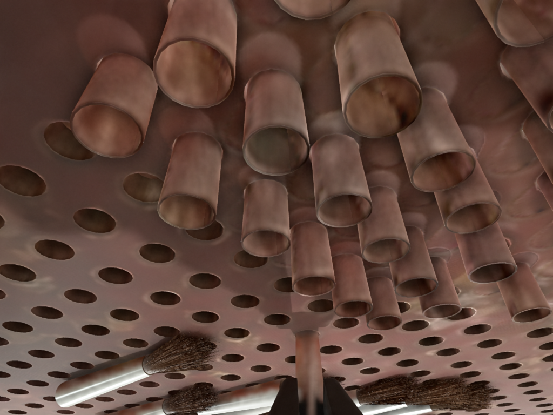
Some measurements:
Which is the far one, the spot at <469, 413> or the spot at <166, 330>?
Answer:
The spot at <469, 413>.
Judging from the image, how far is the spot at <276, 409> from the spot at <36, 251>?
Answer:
5.8 cm.
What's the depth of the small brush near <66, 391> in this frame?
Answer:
13.3 cm.
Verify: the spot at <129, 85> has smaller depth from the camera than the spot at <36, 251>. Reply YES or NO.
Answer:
YES.
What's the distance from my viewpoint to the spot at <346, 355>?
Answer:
12.8 cm.
